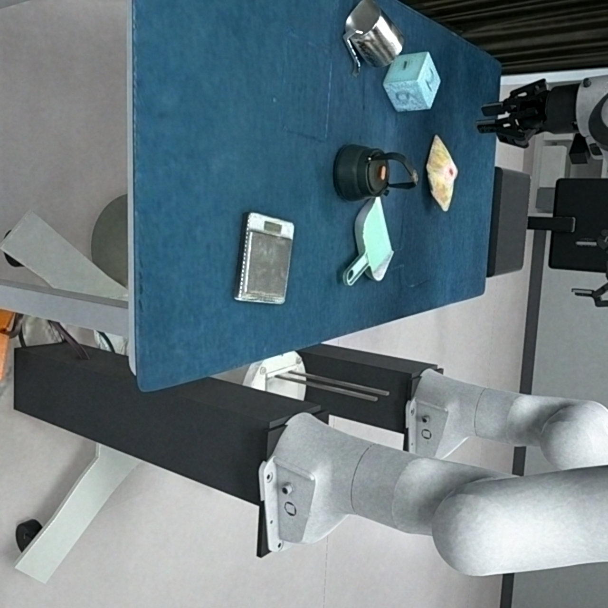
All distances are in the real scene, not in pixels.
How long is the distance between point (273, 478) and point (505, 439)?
56.1cm

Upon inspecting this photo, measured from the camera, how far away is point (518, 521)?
724 millimetres

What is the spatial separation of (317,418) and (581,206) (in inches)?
81.58

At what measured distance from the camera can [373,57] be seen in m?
1.002

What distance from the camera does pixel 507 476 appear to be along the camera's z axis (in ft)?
2.823

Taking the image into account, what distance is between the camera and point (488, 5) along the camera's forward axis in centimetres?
162.3

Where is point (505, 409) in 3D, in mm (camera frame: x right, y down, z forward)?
(413, 217, 1270)

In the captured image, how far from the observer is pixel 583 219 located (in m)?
2.650

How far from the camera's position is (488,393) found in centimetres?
131.2

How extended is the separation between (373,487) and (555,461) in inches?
18.10

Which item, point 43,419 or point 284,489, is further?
point 43,419

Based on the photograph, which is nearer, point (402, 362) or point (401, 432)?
point (401, 432)

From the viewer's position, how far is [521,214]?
2.665m

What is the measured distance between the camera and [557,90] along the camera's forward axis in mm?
958

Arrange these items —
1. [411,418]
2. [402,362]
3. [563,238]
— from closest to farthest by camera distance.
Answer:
[411,418] < [402,362] < [563,238]

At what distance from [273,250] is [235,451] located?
1.128 ft

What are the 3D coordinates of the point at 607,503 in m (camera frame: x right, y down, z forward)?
(0.348, 0.228, 0.709)
